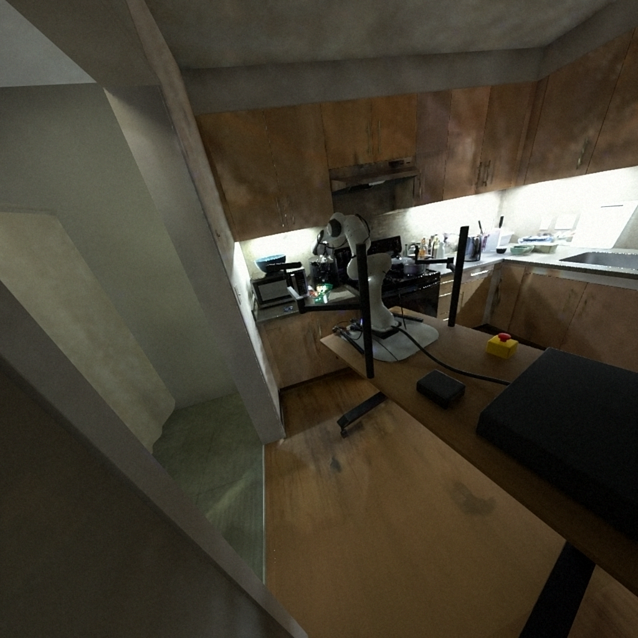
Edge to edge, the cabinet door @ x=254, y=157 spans 0.4 m.
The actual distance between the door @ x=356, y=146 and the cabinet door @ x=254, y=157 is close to 0.8 m.
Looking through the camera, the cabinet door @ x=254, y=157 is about 1.4 m away.
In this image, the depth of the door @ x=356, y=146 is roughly 1.6 m.
